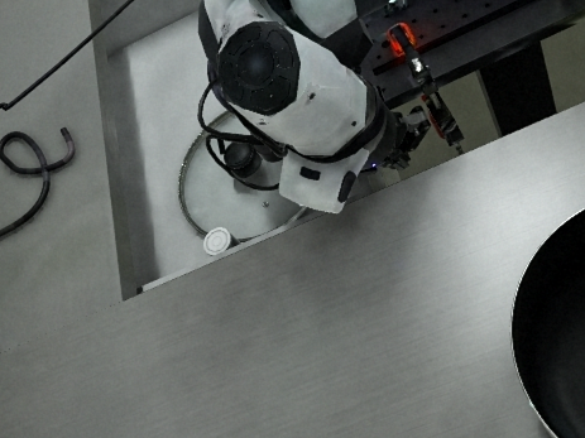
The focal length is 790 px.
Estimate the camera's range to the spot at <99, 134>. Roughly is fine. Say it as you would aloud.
one hundred seven centimetres

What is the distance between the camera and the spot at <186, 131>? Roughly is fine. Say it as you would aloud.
one hundred twenty-seven centimetres

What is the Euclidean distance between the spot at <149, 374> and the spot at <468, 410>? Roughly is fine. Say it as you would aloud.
thirty-five centimetres

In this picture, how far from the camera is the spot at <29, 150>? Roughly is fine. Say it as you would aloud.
one hundred eleven centimetres

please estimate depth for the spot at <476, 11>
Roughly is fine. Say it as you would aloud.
eighty-four centimetres

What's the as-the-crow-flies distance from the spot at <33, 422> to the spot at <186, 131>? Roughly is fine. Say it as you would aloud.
fifty-four centimetres

